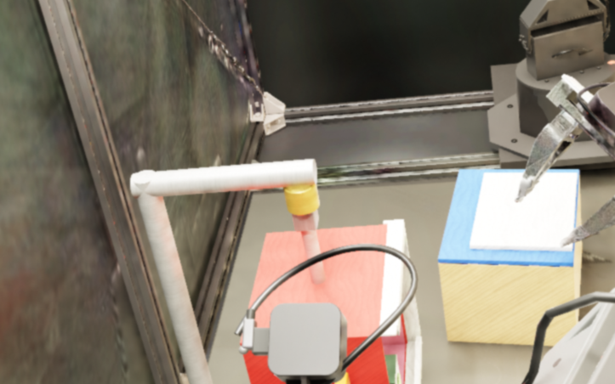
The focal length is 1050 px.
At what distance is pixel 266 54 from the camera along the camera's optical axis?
4.923 feet

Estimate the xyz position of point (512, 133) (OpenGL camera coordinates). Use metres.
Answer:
(0.262, 0.075, -1.339)

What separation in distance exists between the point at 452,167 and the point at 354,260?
50.2 centimetres

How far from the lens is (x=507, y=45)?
60.16 inches

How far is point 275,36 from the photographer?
4.863 feet

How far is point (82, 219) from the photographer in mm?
869

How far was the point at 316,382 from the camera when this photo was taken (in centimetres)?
67.4

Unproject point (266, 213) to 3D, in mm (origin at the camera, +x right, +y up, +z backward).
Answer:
(-52, -28, -1344)

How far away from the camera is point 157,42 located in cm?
110.5

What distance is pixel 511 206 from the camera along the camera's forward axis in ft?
3.529

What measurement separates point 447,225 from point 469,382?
158 millimetres

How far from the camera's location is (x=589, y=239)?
47.01 inches

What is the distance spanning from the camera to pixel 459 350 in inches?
42.28

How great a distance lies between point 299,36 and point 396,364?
26.65 inches

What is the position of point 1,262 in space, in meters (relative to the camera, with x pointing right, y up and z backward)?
(-0.209, -0.048, -0.721)

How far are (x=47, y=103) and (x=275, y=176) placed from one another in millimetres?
187
